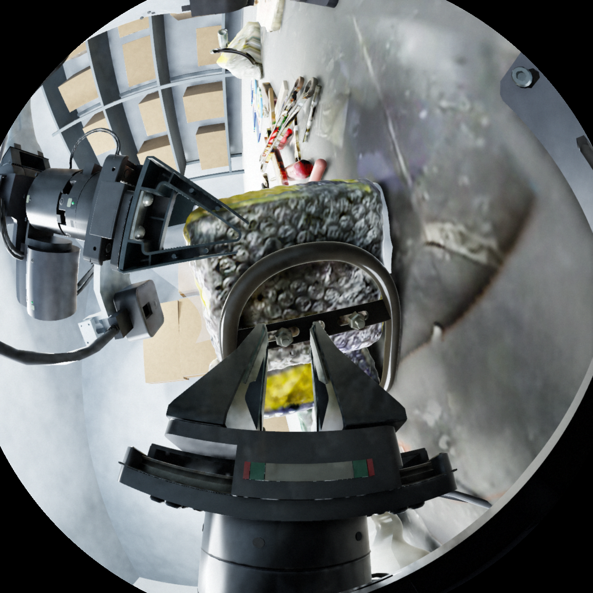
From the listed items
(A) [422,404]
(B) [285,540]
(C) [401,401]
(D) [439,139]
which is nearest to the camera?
(B) [285,540]

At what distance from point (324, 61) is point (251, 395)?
32.5cm

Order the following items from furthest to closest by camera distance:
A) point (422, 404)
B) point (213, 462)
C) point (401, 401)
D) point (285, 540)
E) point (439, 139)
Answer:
point (401, 401), point (422, 404), point (439, 139), point (213, 462), point (285, 540)

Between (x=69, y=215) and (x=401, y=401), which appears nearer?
(x=69, y=215)

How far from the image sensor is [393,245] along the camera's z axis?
0.155 m

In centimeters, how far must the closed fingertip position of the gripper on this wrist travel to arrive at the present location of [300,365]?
6.3

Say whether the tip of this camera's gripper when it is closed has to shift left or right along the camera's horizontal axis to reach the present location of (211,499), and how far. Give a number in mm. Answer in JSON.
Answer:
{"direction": "left", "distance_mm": 18}

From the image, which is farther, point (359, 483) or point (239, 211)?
point (239, 211)

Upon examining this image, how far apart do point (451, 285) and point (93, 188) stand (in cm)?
23.3

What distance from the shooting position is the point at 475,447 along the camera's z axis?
8.5 centimetres

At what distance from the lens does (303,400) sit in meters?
0.181

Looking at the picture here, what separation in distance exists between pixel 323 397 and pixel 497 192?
13.1 centimetres

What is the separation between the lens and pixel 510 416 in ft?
0.216

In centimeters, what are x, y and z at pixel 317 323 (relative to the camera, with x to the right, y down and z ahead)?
(1.2, 1.5, 13.0)

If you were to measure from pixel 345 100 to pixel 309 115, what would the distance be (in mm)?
89

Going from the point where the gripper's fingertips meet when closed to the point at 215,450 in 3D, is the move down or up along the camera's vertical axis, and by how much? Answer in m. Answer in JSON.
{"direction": "down", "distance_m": 0.025}

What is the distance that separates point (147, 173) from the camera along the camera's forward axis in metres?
0.093

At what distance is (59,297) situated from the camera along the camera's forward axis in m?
0.117

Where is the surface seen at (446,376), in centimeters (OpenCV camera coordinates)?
(9.4, 5.0, 11.5)

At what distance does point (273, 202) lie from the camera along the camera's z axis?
130 mm

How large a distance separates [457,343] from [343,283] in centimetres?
8.4

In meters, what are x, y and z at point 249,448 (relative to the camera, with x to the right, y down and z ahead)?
(-0.012, 0.040, 0.051)

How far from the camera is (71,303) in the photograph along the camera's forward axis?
0.434 ft

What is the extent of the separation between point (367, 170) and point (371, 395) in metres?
0.168

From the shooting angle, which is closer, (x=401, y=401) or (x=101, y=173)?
(x=101, y=173)

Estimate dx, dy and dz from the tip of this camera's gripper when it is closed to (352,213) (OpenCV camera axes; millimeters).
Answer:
(41, -77, 6)

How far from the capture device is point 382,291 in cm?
15.0
